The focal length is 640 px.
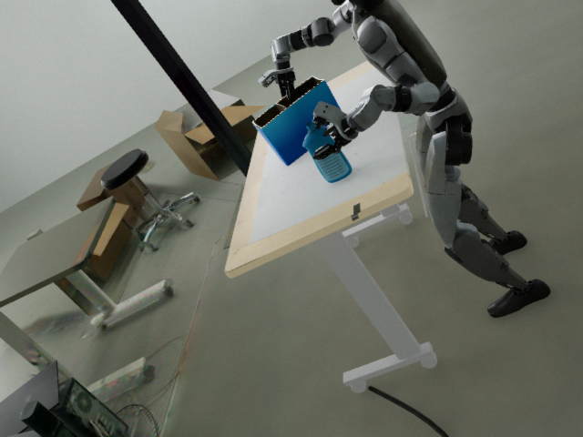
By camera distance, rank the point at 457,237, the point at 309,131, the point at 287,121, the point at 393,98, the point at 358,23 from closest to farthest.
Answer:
1. the point at 393,98
2. the point at 358,23
3. the point at 309,131
4. the point at 457,237
5. the point at 287,121

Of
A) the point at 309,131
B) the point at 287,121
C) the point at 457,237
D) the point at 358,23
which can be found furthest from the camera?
the point at 287,121

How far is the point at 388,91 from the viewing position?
1510mm

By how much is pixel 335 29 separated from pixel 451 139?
1.617 feet

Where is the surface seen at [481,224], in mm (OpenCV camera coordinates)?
(659, 21, 2233)

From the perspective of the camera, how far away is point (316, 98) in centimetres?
207.5

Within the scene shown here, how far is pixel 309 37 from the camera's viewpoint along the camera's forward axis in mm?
1974

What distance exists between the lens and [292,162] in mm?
2119

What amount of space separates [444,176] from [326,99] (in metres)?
0.506

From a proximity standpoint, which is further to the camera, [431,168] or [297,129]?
[297,129]

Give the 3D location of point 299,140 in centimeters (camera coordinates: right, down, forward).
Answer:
(2.5, -25.4, 210.2)

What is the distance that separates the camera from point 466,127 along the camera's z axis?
71.24 inches

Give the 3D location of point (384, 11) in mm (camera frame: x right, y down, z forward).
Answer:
(234, -519, 1611)

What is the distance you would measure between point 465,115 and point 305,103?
1.717 ft

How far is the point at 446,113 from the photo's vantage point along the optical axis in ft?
5.865

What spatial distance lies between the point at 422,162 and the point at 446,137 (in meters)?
0.306

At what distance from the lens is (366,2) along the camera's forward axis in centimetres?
164.3

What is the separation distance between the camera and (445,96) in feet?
5.874

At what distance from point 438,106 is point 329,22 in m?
0.431

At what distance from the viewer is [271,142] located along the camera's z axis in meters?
2.075

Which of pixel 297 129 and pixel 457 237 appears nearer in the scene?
pixel 457 237

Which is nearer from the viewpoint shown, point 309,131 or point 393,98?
point 393,98

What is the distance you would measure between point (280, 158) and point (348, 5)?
0.570m
